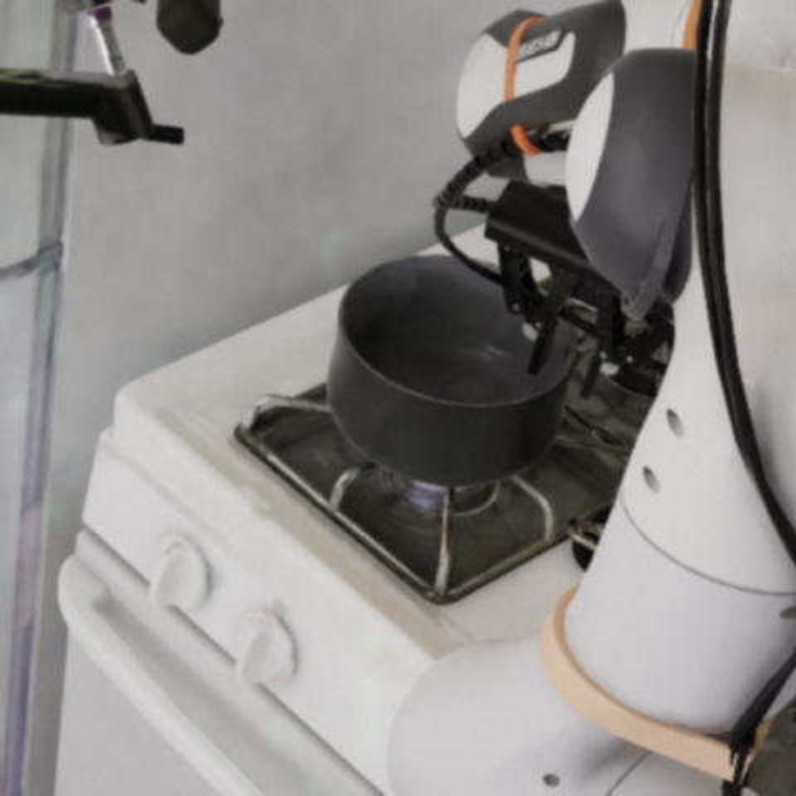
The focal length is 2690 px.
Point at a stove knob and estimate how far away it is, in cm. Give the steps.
Location: (259, 660)
Edges: (238, 647), (295, 649)
Size in pixels = √((295 - 238)² + (649 - 647)²) = 57 px
Real size ≈ 3.8 cm
Distance from the camera = focal length · real size / size in pixels = 2690 · 3.8 / 57 = 179.3 cm
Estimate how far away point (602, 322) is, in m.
1.785
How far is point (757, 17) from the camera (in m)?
1.241
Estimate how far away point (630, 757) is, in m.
1.273
